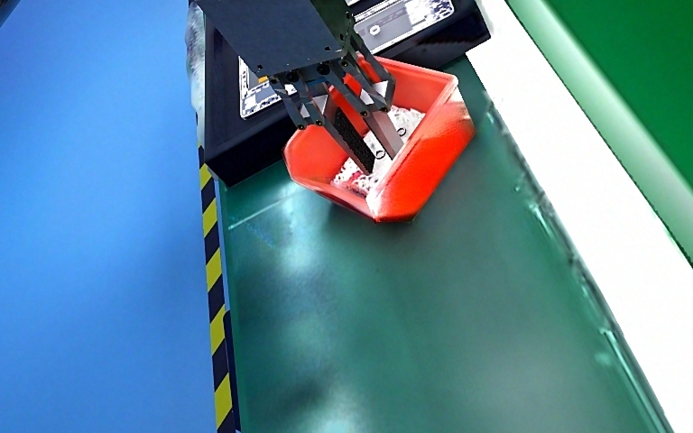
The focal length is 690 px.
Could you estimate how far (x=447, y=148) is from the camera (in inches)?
24.06

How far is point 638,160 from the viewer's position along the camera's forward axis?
0.584 meters

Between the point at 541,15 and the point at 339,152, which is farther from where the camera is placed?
the point at 541,15

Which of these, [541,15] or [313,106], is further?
[541,15]

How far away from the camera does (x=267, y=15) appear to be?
0.481 metres

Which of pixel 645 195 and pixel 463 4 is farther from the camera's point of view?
pixel 463 4

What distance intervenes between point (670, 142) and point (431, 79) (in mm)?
208

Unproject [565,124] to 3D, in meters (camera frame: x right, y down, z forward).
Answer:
(0.186, -0.079, 0.584)

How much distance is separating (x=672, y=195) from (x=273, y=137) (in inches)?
15.16

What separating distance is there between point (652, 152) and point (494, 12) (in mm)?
228

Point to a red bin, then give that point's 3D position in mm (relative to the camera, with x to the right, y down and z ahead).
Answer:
(306, 152), at (-38, -61, 653)

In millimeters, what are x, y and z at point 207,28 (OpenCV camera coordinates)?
(-180, -245, 895)

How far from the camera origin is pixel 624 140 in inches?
23.68

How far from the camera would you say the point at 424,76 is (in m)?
0.608

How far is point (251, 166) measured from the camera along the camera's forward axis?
74.6 centimetres

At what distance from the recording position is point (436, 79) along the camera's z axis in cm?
60.0

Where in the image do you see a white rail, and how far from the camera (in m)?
(602, 200), 0.526 m

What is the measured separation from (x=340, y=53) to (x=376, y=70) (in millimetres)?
61

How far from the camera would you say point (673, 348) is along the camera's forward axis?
44.2 centimetres
